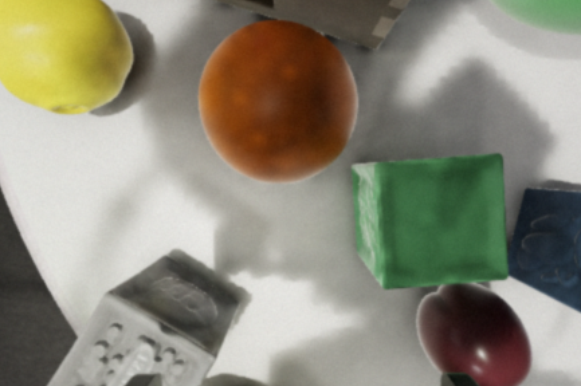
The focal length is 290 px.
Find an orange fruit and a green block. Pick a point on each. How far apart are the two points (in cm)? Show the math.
Orange fruit: pixel (277, 93), depth ≈ 10.1 cm
Green block: pixel (460, 237), depth ≈ 12.4 cm
Gap across the image ≈ 9.4 cm
Depth gap = 12.4 − 10.1 = 2.3 cm
Distance = √(gap across the image² + depth gap²) = √(9.4² + 2.3²) = 9.7 cm
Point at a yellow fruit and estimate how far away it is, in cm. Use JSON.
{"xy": [63, 73], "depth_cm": 12.5}
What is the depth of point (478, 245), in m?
0.124
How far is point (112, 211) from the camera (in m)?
0.173
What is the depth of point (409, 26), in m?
0.171
